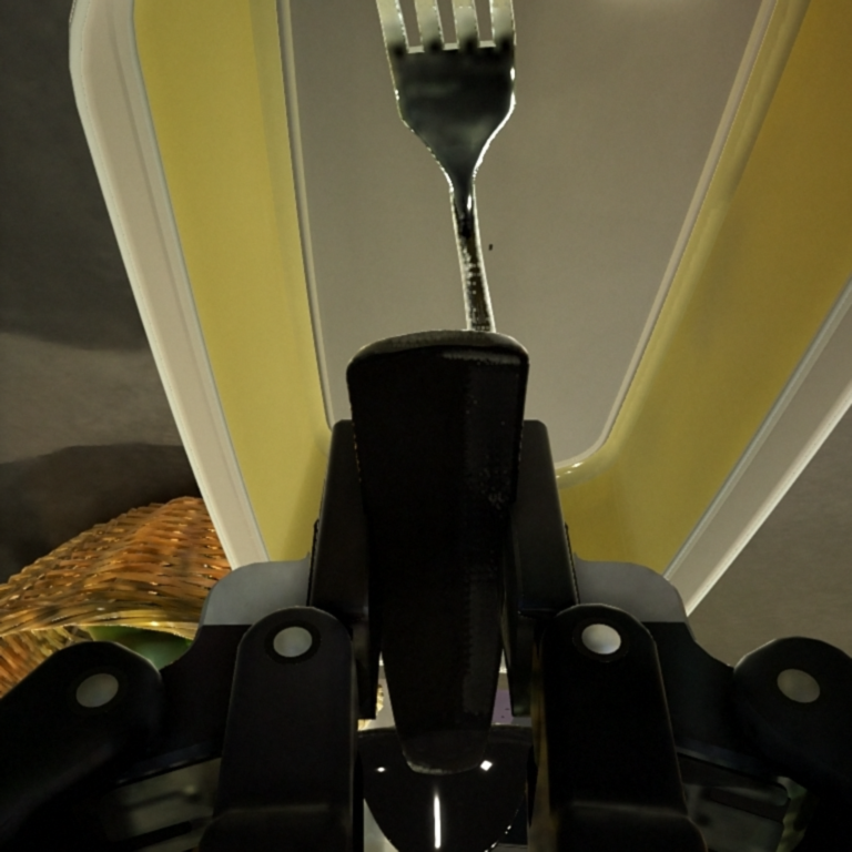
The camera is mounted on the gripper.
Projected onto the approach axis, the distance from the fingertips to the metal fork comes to 7.8 cm.
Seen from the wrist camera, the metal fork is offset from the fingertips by 0.3 cm to the right.
